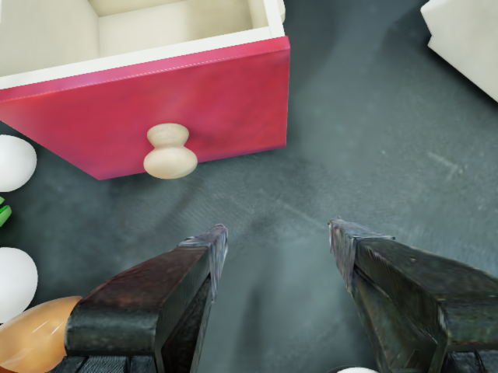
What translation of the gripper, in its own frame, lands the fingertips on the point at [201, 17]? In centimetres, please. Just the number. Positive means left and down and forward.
+4.6, -7.3, +13.4
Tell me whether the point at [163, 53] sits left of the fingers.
Yes
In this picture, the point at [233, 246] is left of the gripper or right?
left
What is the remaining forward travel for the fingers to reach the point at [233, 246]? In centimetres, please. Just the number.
3.6
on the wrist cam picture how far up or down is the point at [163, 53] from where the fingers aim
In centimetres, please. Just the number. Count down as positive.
-7.0
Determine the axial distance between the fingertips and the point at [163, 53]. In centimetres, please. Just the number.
0.9
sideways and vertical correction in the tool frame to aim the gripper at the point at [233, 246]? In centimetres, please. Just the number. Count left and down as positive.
+2.2, +4.1
